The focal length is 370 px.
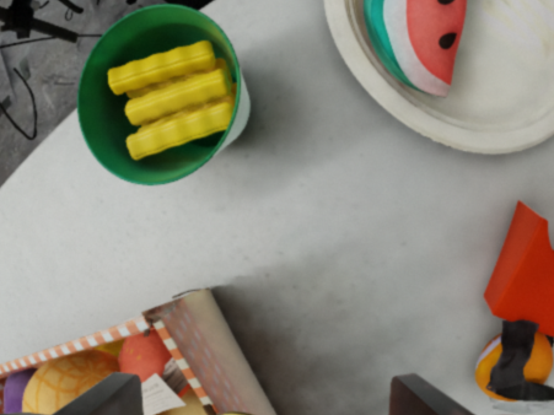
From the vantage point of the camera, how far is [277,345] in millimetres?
243

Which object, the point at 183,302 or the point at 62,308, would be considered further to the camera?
the point at 62,308

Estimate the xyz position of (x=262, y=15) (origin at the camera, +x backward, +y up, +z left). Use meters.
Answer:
(-0.209, 0.119, 0.009)

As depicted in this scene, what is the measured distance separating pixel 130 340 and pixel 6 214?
18.5 centimetres

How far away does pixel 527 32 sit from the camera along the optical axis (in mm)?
180

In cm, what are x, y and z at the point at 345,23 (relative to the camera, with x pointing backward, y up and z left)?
(-18.3, 10.0, -3.8)

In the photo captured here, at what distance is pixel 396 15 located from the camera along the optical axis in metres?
0.158

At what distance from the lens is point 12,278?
0.276 m

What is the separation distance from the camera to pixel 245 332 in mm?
245

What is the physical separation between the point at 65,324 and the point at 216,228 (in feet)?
0.563

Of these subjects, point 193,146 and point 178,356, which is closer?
point 178,356

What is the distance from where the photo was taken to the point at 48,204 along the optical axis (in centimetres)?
25.5

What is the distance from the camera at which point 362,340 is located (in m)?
0.233

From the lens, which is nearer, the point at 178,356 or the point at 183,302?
the point at 178,356

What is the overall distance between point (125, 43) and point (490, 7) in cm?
21.2

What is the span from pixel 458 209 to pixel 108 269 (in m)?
0.246

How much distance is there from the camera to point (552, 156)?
0.635ft

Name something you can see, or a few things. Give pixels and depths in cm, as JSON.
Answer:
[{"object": "toy fry", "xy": [205, 123], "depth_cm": 16.5}]
